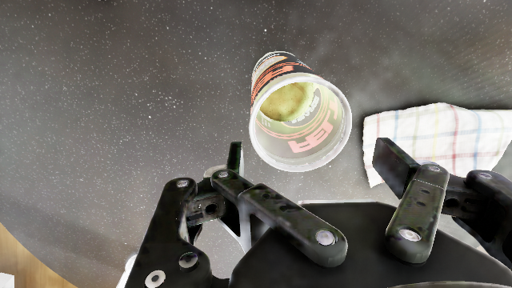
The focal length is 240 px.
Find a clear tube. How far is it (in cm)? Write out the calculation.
Location: (284, 147)
Endpoints: (251, 87), (338, 152)
Span in the image = sqrt((338 - 251)^2 + (152 - 87)^2) = 109 px
Real span: about 10.1 cm
Distance = focal length * real span / span in the image = 240 * 10.1 / 109 = 22.2 cm
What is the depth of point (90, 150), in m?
0.431
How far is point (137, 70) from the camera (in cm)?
37.2
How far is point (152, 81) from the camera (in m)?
0.379
